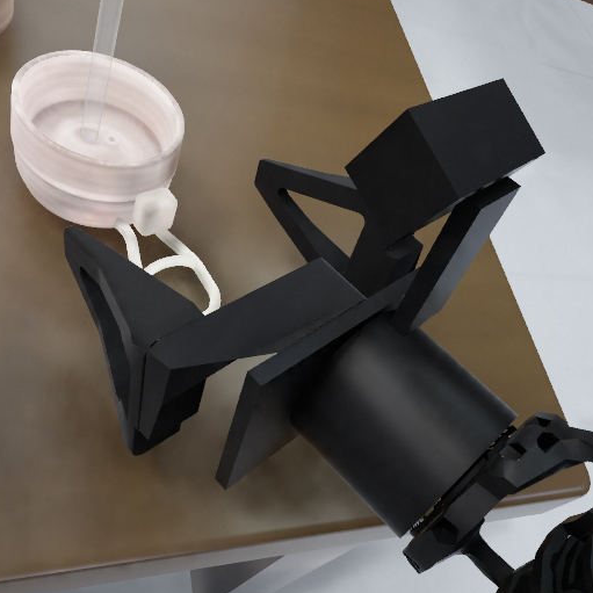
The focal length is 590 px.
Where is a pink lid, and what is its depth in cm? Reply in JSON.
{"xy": [74, 139], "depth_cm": 25.8}
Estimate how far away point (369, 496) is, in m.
0.188
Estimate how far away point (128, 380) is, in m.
0.205
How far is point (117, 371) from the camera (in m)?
0.204
